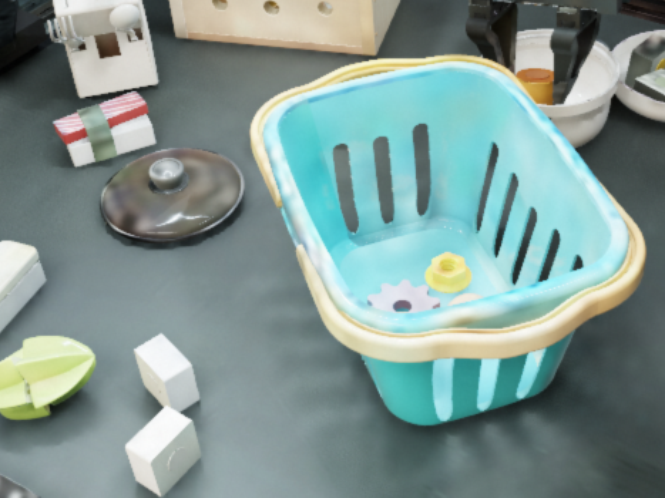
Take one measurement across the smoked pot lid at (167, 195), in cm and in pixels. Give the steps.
Actual size ≈ 11.6 cm
Edges: (101, 195), (243, 195)
Apparent size = 243 − 101 = 142 px
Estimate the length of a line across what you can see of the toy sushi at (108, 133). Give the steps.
Actual size ≈ 4.1 cm
Edges: (102, 109), (115, 156)
Apparent size = √((115 − 102)² + (156 − 109)²) = 49 px
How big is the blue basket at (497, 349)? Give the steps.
Actual size ≈ 26.6 cm
Edges: (328, 74), (555, 373)
Apparent size = √((555 − 328)² + (373 − 74)²) = 375 px
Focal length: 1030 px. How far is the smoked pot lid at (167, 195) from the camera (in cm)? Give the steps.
Distance = focal length × actual size / apparent size = 1030 × 11.6 / 142 = 84.1 cm
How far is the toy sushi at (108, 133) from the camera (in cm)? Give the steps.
Distance = focal length × actual size / apparent size = 1030 × 4.1 / 49 = 86.2 cm
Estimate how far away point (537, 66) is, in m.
0.920
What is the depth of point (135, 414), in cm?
68.2
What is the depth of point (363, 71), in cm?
74.6
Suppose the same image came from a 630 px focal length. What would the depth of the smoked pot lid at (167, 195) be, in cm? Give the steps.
Distance = focal length × actual size / apparent size = 630 × 11.6 / 142 = 51.5 cm
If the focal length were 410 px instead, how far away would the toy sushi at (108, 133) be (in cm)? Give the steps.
Distance = focal length × actual size / apparent size = 410 × 4.1 / 49 = 34.3 cm
